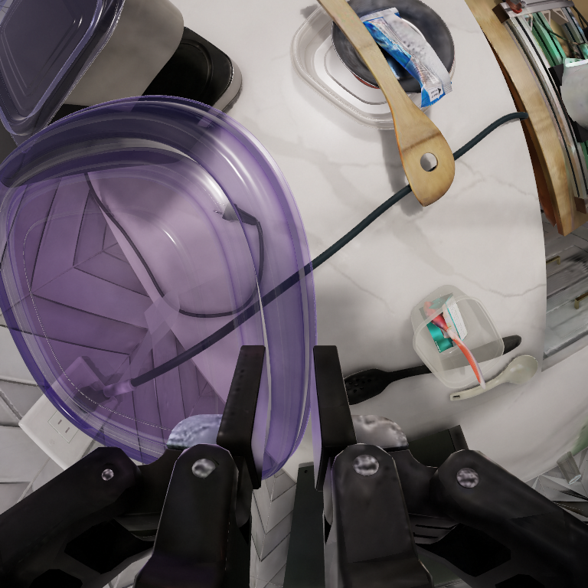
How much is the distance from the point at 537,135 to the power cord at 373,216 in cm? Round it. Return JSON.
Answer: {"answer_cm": 53}
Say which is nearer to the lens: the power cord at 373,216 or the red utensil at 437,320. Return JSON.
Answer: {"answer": "power cord"}
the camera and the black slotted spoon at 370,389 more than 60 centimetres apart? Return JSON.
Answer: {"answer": false}
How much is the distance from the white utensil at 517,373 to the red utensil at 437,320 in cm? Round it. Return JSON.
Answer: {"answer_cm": 26}
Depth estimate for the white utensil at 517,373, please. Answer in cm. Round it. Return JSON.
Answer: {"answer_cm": 43}
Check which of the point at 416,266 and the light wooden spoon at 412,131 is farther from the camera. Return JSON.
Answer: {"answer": "point at 416,266"}
